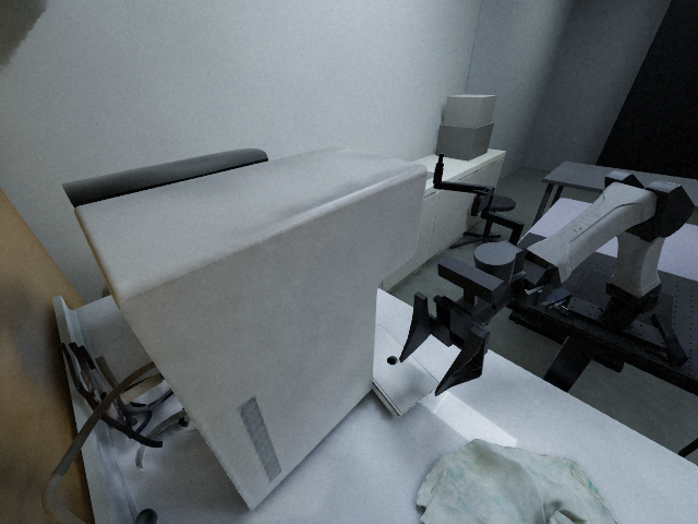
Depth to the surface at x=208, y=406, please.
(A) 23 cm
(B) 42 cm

(A)

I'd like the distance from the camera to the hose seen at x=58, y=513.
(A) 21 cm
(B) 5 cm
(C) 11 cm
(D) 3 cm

(A)

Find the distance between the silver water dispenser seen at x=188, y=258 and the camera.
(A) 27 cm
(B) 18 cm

(B)

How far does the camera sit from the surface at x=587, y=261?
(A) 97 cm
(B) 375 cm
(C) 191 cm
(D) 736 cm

(A)

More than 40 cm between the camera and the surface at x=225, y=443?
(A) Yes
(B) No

(B)

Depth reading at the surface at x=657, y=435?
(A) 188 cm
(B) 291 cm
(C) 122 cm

(C)

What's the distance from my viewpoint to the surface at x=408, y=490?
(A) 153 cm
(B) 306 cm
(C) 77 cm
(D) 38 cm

(D)

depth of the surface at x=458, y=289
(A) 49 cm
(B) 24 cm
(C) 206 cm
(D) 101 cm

(C)

